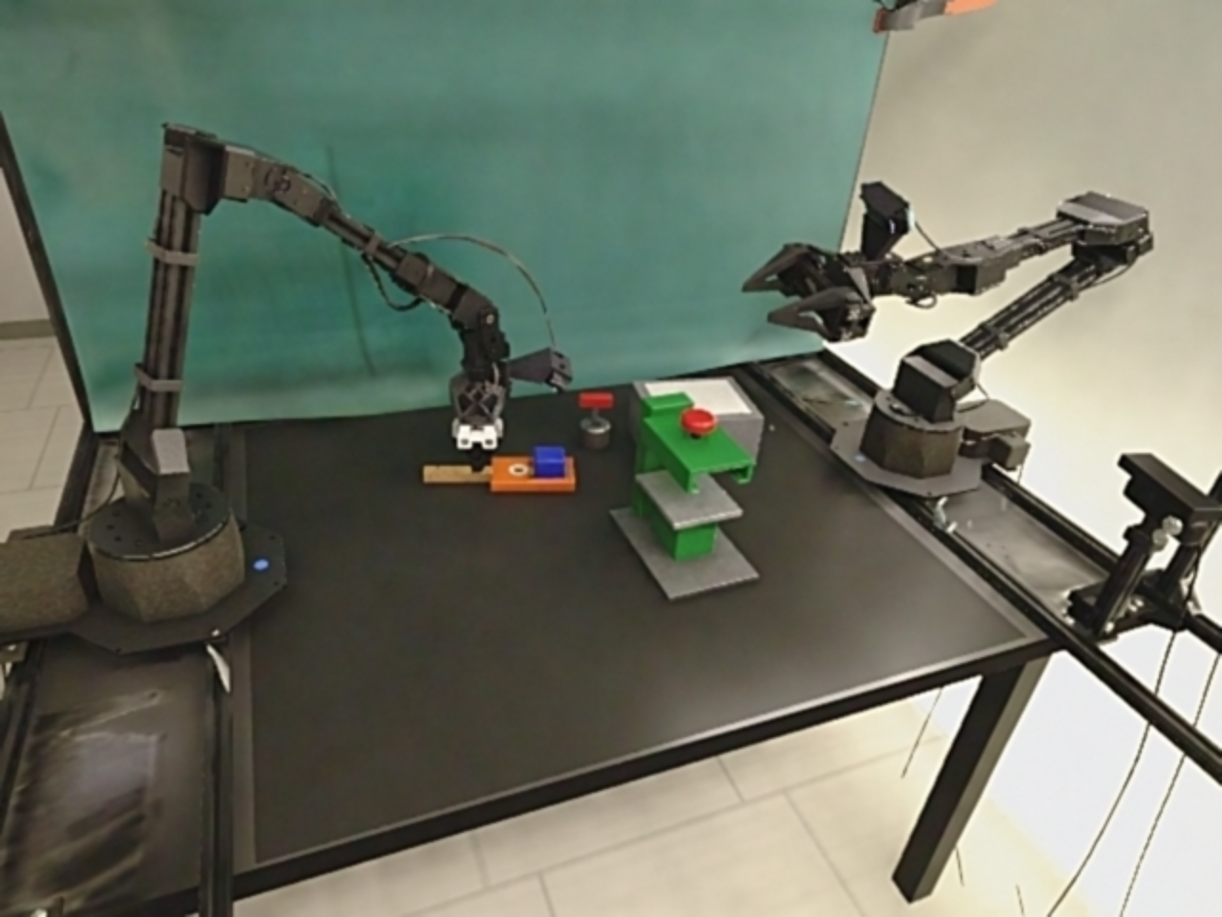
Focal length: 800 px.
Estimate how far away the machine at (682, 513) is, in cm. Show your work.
Real size ≈ 24.4 cm
Opposite edges: (678, 391), (685, 597)
Size in the image = √((685 − 678)² + (597 − 391)²) = 206 px
Distance = focal length × real size ÷ size in the image = 800 × 24.4 ÷ 206 = 94.8 cm
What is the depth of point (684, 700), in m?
0.78
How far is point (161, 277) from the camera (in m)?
0.69
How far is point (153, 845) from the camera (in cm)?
62.4
